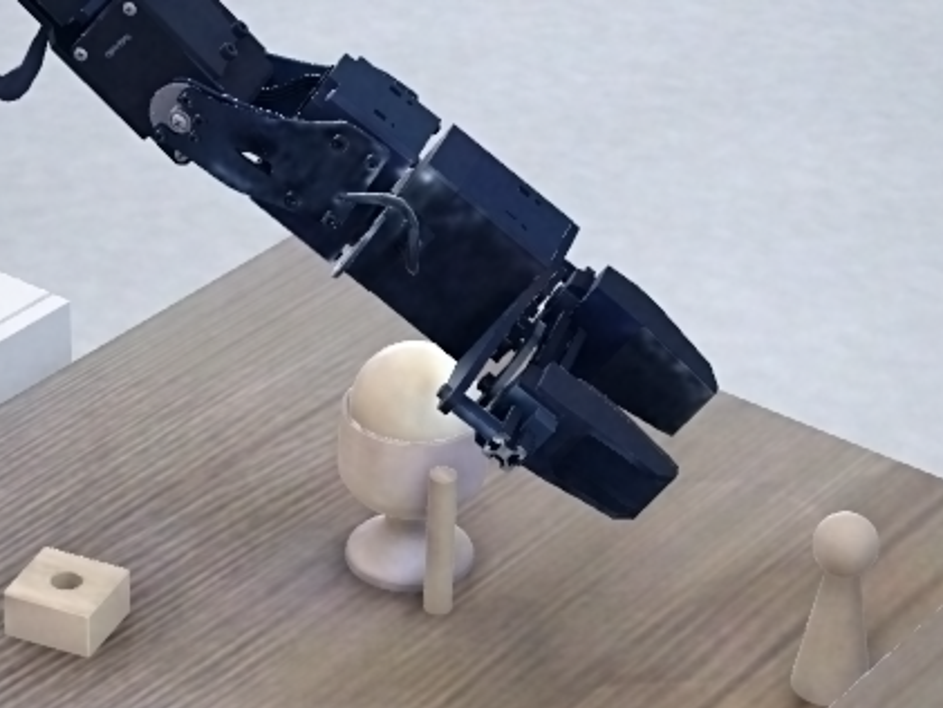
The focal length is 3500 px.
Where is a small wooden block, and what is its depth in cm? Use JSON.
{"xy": [34, 612], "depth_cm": 107.9}
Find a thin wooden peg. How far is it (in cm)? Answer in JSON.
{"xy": [435, 536], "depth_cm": 109.1}
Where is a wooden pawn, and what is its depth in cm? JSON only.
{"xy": [834, 668], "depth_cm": 107.0}
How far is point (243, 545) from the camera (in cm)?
113.7
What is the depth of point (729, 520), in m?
1.162
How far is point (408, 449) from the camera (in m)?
1.085
